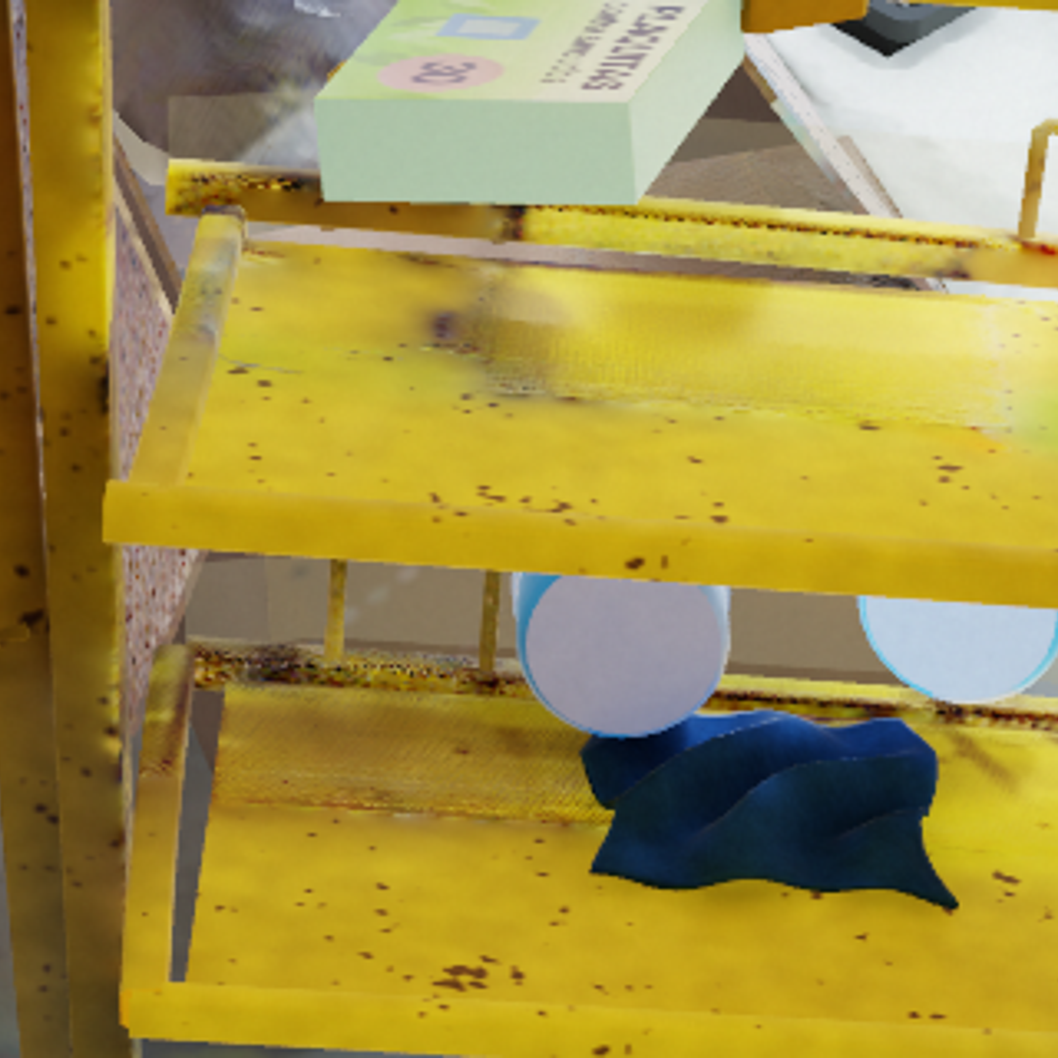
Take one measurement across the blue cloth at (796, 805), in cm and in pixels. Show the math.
Real size ≈ 8.7 cm
Opposite edges: (595, 795), (928, 813)
Size in pixels = sqrt((928 - 595)^2 + (813 - 795)^2) = 333 px
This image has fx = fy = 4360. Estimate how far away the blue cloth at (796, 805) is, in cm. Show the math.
Depth = focal length * real size / size in pixels = 4360 * 8.7 / 333 = 113.9 cm
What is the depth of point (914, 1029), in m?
1.046
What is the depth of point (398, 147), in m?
0.918
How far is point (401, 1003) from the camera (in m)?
1.037
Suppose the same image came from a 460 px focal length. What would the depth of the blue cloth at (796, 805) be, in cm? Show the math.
Depth = focal length * real size / size in pixels = 460 * 8.7 / 333 = 12.0 cm
